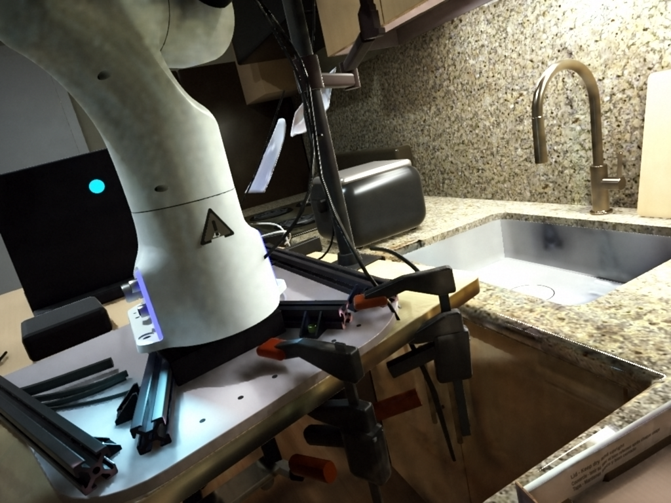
Which of the point at (173,454) and the point at (137,245) is the camera farther from?
Answer: point at (137,245)
I want the one farther from the camera, the point at (92,190) or the point at (452,63).
Answer: point at (452,63)
please estimate depth for the point at (50,390)
I need it in meters. Leave out the unit.
Answer: 0.519
Checking: how far is the point at (52,24) from my camera right now (meters)? Leave out the unit.
Answer: 0.329
